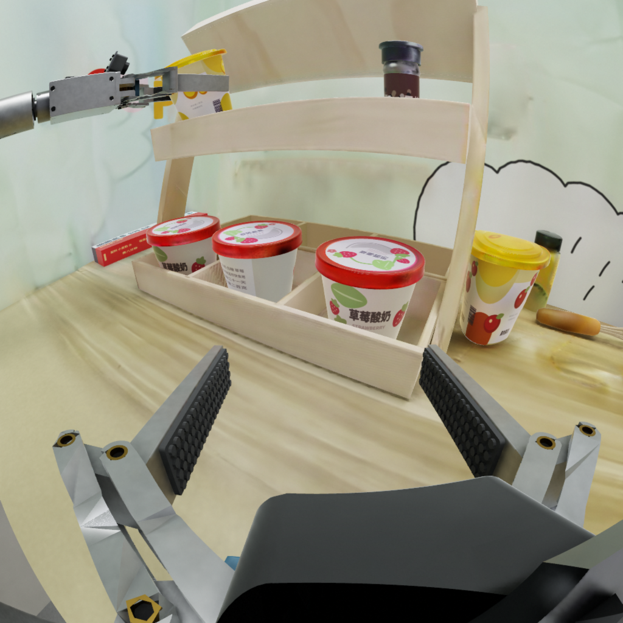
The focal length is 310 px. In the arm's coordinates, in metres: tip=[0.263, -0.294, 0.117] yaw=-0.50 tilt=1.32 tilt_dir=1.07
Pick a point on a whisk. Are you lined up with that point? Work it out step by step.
Whisk: pixel (584, 324)
Where the gripper would land if it went straight down: (321, 451)
Gap right in the picture: about 0.354 m
Gap up in the picture: about 0.125 m
Picture right, in the arm's axes = (cos(yaw), sin(yaw)) = (cos(-0.50), sin(-0.50)) = (0.878, -0.479)
Picture up, in the arm's axes = (-sin(yaw), cos(yaw)) = (0.479, 0.878)
Move = gap right * picture right + gap up * picture up = 0.354 * (0.878, -0.479) + 0.125 * (0.479, 0.878) = (0.371, -0.060) m
Goal = tip + move = (0.263, -0.294) + (0.371, -0.060) = (0.634, -0.354) m
Distance to move = sqrt(0.371^2 + (-0.060)^2) = 0.376 m
Lined up (within 0.02 m)? 0.376 >= 0.02, so no
